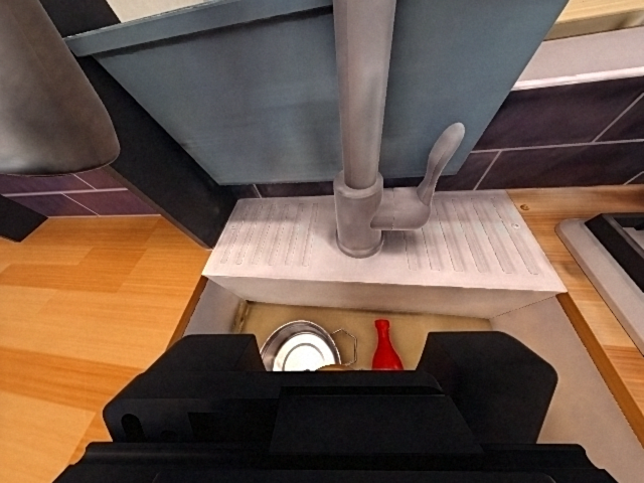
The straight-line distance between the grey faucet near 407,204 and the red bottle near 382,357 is 15 cm.
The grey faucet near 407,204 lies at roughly 14 cm from the camera.
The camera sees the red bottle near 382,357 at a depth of 19 cm.
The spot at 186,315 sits 18 cm from the camera.
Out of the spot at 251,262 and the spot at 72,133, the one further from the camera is the spot at 251,262.
